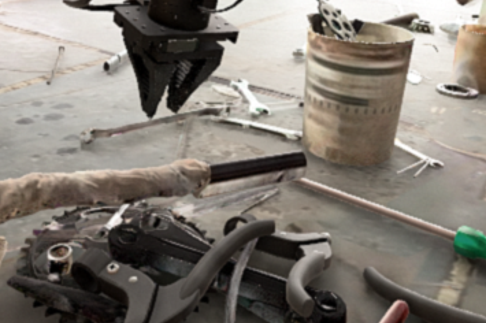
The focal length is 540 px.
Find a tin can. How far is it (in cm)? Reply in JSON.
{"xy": [375, 81], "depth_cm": 59.8}
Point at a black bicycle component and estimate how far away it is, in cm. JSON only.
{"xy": [110, 319], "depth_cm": 36.7}
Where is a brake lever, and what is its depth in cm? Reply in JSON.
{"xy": [147, 319], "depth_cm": 35.0}
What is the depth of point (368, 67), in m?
0.59
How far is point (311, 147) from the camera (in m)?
0.66
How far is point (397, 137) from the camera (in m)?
0.72
